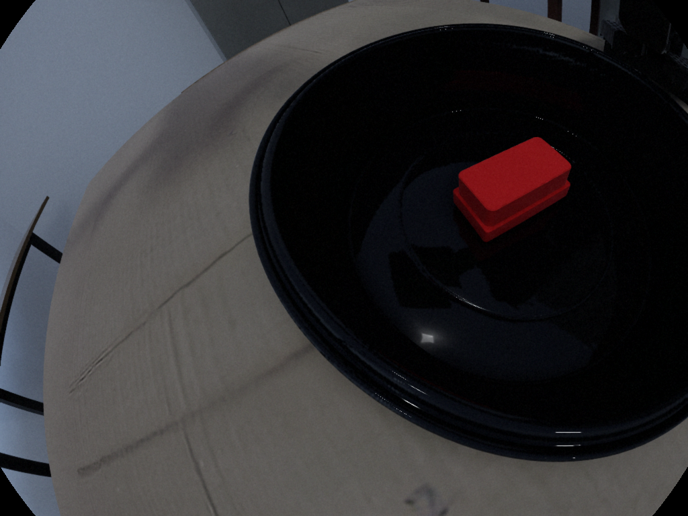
Query: Say which is nearer to the lens: the red block at <511, 173> or the point at <412, 172>.
Result: red block at <511, 173>
Query: depth from camera for the point at <349, 248>
Measure in cm. No need to be exact. Digits only.
Result: 9
Query: Less than 3 cm between the lens and the point at <613, 201>?
Result: no
